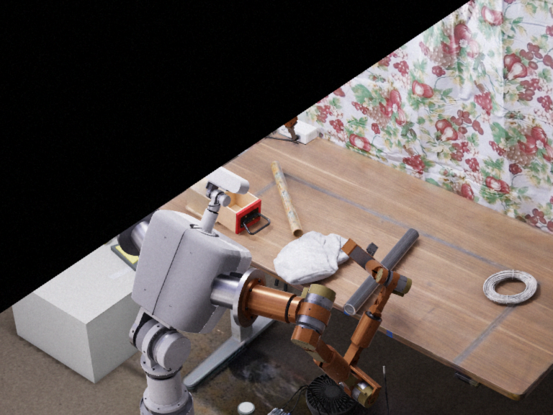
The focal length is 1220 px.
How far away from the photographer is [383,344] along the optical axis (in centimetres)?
500.7

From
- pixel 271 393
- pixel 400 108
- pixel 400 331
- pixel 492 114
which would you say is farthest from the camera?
pixel 271 393

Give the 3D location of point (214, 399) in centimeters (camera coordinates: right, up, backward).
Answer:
(-24.0, -74.9, -477.1)

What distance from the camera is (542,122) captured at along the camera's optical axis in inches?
155.70

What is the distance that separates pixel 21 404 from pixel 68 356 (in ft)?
0.880

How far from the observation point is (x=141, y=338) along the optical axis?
3.526 m

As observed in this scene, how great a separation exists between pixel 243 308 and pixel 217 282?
0.114 metres

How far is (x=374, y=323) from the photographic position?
3569 millimetres

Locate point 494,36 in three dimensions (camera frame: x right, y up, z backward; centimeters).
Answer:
(69.5, 54.5, -389.9)

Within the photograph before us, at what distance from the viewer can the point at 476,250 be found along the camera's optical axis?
4.079 meters

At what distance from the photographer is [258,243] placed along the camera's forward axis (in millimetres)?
4142

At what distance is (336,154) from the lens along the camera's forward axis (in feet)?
15.013

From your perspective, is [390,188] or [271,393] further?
[271,393]

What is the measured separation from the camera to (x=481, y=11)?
3910mm

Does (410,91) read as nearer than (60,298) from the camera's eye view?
Yes

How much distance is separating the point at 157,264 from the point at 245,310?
0.309 m

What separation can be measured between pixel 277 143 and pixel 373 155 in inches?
14.89
